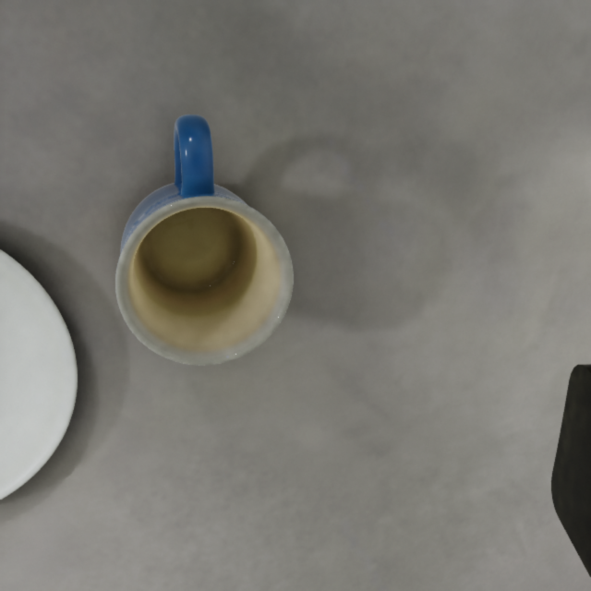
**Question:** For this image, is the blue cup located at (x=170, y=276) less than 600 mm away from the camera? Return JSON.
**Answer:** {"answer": true}

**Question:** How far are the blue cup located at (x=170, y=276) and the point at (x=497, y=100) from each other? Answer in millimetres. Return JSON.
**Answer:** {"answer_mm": 174}

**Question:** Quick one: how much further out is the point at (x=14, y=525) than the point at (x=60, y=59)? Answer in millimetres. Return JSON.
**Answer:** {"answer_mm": 59}

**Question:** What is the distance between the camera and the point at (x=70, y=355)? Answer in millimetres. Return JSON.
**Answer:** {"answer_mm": 277}

